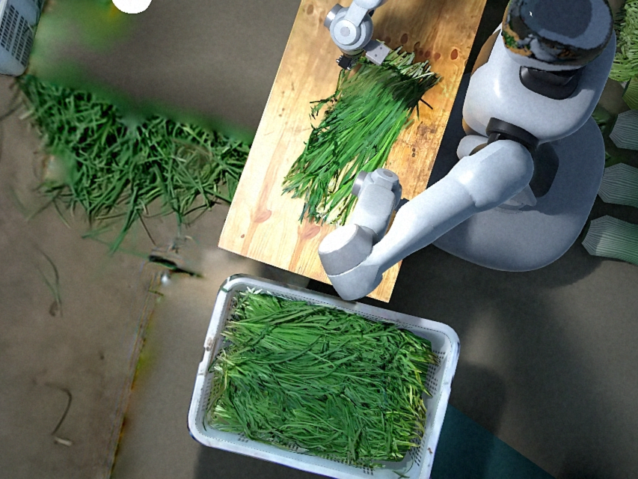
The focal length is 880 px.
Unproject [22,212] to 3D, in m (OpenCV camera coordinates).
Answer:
(-0.966, -0.089, 2.878)

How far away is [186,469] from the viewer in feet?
9.155

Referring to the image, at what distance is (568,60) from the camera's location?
1.425 meters

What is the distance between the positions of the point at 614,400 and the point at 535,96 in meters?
1.482

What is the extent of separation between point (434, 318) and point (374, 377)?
15.27 inches

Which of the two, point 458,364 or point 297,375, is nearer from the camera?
point 297,375

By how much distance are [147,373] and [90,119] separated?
847mm

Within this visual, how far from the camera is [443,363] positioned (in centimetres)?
249.1

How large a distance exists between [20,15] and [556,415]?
6.866 feet

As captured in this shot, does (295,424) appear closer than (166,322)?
Yes

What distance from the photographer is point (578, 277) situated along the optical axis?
9.194 feet

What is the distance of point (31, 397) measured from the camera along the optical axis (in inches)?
111.23

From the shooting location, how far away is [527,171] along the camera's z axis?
1640 millimetres

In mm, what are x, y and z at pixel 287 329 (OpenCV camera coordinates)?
(-89, 256, 2513)

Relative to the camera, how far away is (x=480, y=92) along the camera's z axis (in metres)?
1.688

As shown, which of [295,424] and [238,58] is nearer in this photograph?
[295,424]

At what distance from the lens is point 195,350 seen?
9.257ft

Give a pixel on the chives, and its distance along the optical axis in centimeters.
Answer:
(270, 369), 250.0 centimeters
